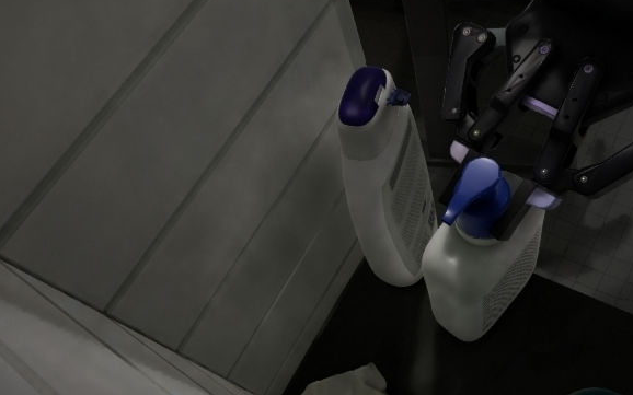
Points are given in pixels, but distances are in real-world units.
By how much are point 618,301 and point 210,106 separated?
1.33 m

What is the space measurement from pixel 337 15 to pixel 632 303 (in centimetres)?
127.0

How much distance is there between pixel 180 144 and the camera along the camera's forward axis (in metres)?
0.26

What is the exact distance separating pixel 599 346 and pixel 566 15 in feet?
0.88

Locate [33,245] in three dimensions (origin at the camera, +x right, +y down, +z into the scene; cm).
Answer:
(-11.3, 1.9, 21.6)

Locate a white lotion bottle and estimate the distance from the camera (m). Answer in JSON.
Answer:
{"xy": [455, 290], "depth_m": 0.337}

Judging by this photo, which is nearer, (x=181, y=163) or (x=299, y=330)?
(x=181, y=163)

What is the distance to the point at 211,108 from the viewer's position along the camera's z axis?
0.27 meters

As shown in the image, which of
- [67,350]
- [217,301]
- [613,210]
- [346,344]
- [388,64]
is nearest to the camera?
[67,350]

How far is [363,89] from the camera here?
0.32m

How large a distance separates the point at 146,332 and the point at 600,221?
1.40 meters

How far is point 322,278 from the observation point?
0.46 metres

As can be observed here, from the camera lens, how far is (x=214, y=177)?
11.61 inches

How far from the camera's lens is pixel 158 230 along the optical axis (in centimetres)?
27.3

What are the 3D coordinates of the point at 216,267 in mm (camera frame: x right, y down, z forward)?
(-60, 42, 327)

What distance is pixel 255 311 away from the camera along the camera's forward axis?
0.39 meters

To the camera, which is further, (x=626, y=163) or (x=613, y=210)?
(x=613, y=210)

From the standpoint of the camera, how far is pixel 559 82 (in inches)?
11.44
